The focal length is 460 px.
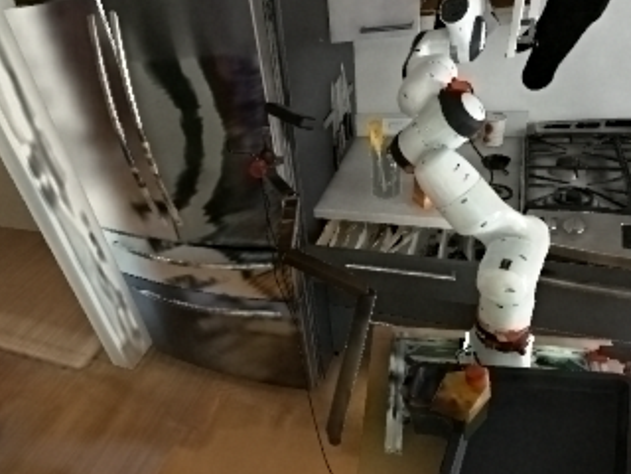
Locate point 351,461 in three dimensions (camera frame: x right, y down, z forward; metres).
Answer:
(0.113, 0.916, 1.895)

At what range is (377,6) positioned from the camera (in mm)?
1633

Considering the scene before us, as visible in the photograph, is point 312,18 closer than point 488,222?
No

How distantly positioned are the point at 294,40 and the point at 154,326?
1.526 metres

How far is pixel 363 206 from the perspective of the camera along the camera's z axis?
176.4 centimetres

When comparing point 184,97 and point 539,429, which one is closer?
point 539,429

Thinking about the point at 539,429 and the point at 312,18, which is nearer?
the point at 539,429

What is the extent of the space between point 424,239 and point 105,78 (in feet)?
4.088

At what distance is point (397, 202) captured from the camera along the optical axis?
5.791 ft

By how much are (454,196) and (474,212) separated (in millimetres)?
52

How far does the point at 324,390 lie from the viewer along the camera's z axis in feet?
7.141

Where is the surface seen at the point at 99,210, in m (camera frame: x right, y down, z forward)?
(-0.947, -0.112, 1.833)

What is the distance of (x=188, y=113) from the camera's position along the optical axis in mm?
1401

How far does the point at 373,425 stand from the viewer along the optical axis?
1.217 meters

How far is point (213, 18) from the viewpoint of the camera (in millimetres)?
1224

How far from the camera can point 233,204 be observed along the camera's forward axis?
1575 mm

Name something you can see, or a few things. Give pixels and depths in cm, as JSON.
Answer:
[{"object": "hanging black oven mitt", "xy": [582, 2], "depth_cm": 145.7}]

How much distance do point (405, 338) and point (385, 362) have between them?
9.0cm
